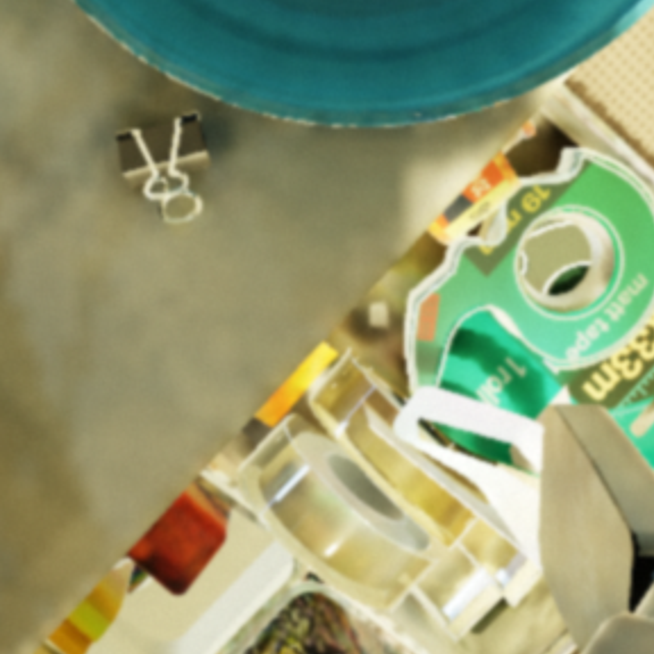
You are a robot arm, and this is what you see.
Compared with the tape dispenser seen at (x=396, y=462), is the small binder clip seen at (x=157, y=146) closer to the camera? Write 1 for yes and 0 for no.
1
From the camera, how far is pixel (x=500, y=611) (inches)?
About 18.5 in.
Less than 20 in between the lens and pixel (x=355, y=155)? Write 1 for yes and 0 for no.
1
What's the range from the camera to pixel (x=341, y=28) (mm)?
About 230 mm from the camera.
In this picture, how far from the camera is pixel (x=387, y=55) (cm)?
Maybe 22.6 cm.
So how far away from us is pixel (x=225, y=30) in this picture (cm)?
About 22.3 cm.
